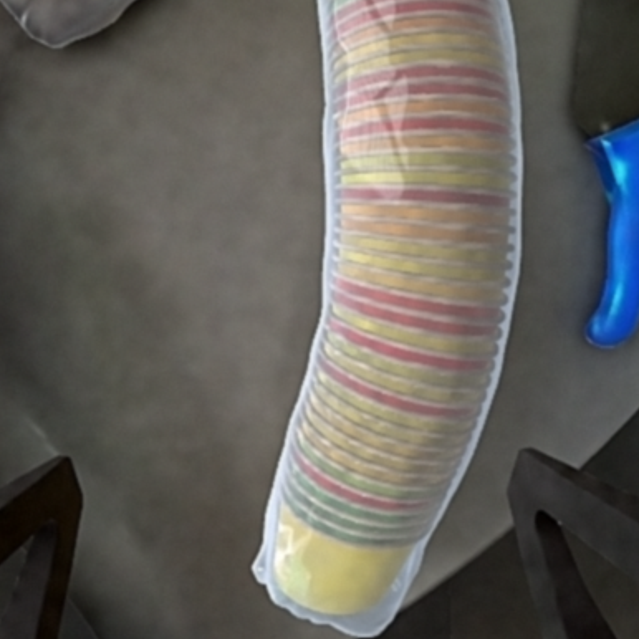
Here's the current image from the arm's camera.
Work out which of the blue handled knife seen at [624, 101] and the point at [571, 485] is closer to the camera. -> The point at [571, 485], by the look of it.
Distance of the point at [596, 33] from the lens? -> 0.239 meters, roughly.
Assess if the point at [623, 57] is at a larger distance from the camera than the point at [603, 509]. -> Yes
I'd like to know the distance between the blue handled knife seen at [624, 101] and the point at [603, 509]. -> Roughly 0.263 meters in a straight line.
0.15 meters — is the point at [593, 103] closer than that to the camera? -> No
